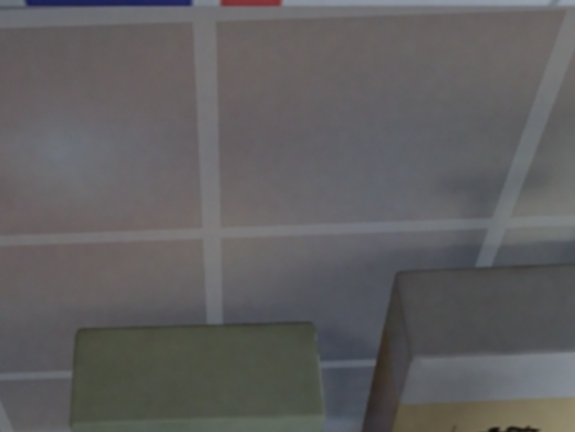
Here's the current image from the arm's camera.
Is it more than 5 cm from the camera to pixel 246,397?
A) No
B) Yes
B
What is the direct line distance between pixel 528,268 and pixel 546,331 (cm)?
0.7 cm
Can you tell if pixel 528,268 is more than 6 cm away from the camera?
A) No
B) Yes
B
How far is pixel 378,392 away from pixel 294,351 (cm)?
1.5 cm
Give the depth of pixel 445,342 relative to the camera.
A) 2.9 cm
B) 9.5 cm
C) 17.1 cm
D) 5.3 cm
B
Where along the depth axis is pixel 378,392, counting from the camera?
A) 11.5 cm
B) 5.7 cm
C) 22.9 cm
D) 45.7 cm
A
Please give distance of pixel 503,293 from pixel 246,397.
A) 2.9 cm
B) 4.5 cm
A
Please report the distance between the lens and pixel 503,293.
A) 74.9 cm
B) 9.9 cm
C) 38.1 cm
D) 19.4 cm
B
